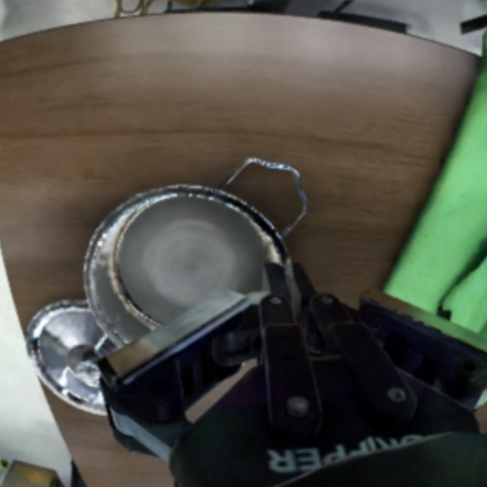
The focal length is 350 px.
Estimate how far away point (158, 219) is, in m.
0.173
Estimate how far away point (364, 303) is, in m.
0.121
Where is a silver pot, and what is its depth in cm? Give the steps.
Pixel: (180, 248)
Edges: (84, 287), (305, 213)
Apparent size = √((305 − 84)² + (287 − 213)²) = 233 px
Real size ≈ 10.8 cm
Distance from the camera = focal length × real size / apparent size = 350 × 10.8 / 233 = 16.2 cm
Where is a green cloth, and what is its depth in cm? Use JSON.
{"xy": [477, 278], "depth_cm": 17.3}
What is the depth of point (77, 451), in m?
0.253
